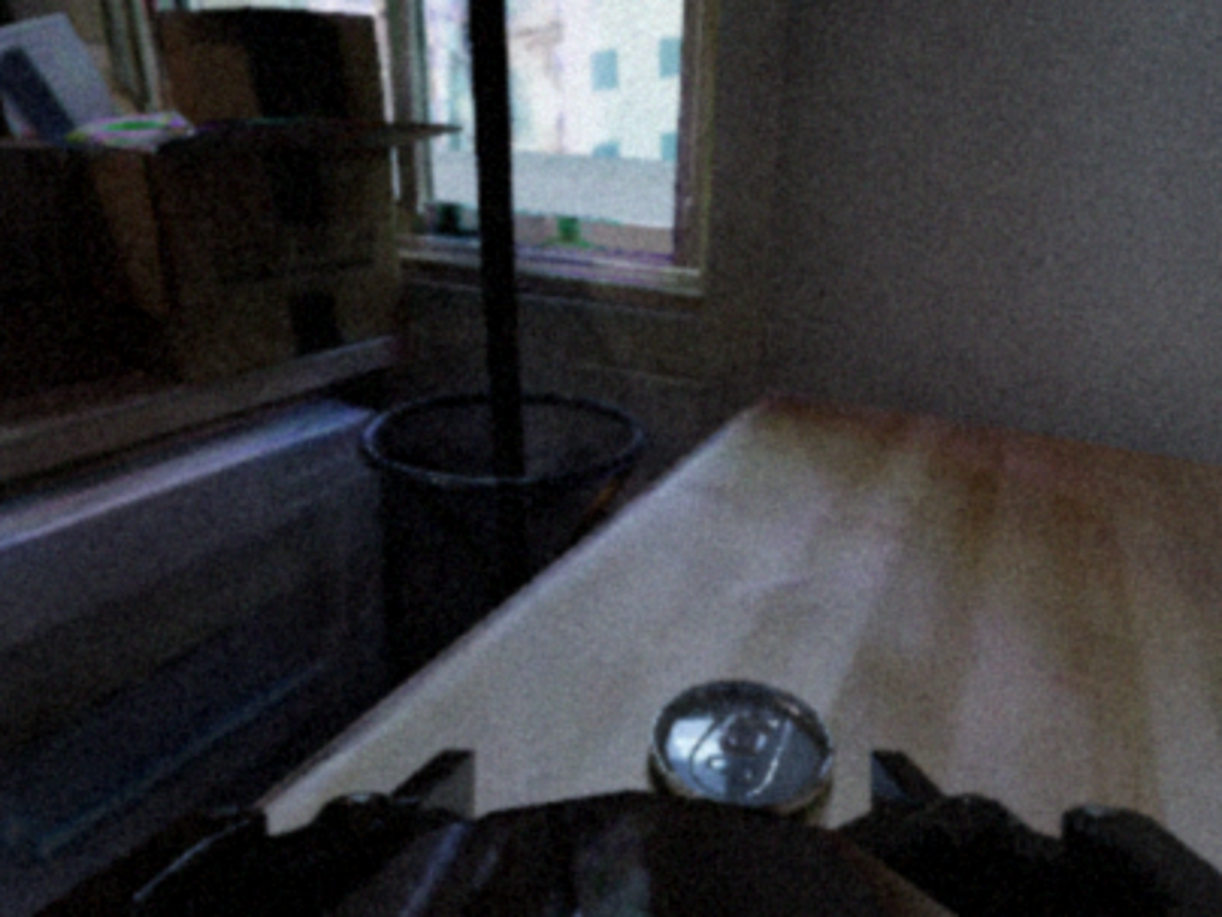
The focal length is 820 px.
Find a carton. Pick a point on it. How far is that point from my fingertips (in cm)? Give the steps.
Where the fingertips would meet: pixel (672, 781), depth ≈ 18.8 cm
Carton: pixel (297, 255), depth ≈ 105.0 cm
Forward = object depth - fingertip depth = 105.0 - 18.8 = 86.2 cm
Right of the fingertips ≈ -49.9 cm
Down from the fingertips ≈ -32.5 cm
Total distance = √(forward² + right² + down²) = √(86.2² + (-49.9)² + (-32.5)²) = 104.8 cm
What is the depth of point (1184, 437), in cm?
88.4
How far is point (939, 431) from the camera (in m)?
0.93
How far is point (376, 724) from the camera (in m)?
0.43
